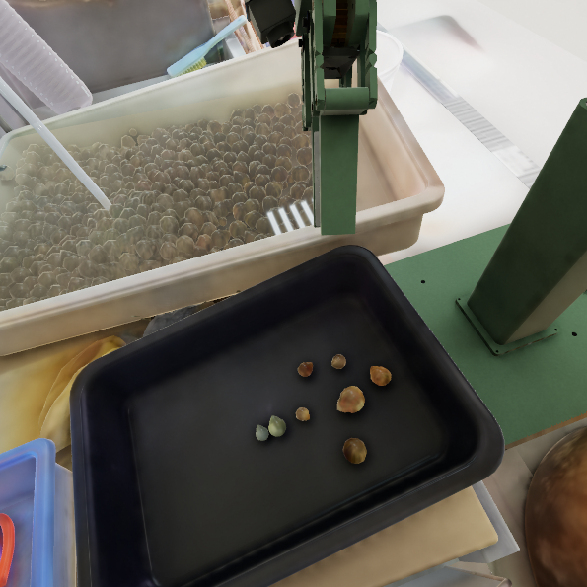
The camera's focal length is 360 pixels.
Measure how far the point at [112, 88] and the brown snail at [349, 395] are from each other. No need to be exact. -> I get 102 cm.
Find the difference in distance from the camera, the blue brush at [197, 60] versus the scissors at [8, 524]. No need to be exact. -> About 57 cm further away.
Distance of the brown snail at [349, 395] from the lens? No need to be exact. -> The brown snail at [349, 395] sits about 34 cm away.
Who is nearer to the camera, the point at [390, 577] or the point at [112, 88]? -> The nearer one is the point at [390, 577].
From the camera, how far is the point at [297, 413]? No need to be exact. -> 35 cm from the camera.
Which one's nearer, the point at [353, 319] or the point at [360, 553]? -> It looks like the point at [360, 553] is nearer.
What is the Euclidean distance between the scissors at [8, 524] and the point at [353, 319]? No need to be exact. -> Around 39 cm, point to point.
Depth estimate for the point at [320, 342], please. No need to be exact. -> It's roughly 40 cm from the lens.
